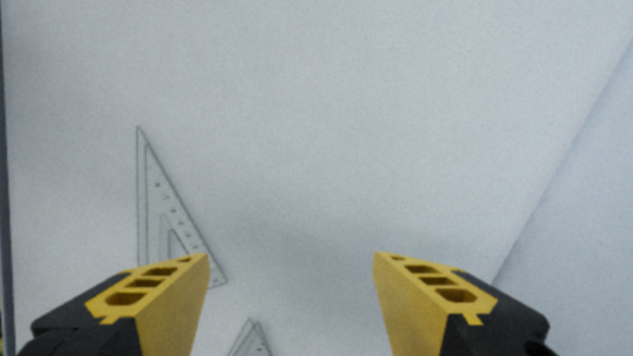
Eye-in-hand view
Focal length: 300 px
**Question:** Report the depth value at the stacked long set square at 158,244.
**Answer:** 196 mm

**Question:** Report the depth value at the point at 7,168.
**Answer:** 170 mm

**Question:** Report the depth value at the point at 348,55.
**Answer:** 163 mm

